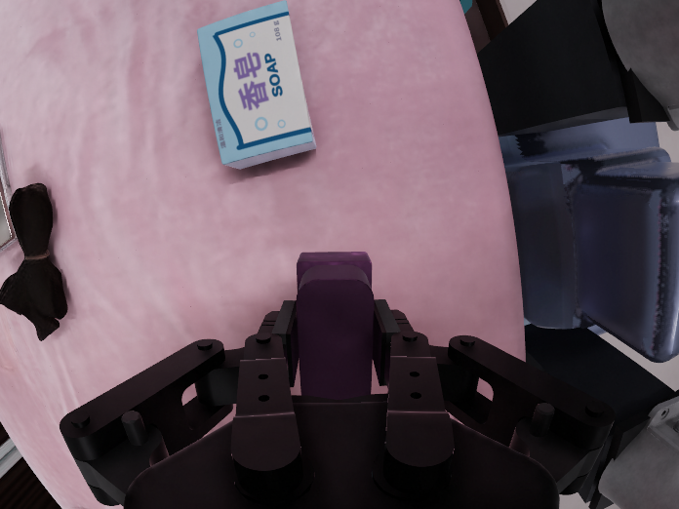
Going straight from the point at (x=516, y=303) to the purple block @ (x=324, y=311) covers 196mm.
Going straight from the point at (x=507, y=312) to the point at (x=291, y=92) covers 226mm.
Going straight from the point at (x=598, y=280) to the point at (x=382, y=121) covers 345mm.
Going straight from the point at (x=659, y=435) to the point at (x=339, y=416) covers 444mm.
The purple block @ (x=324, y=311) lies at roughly 127mm from the camera.
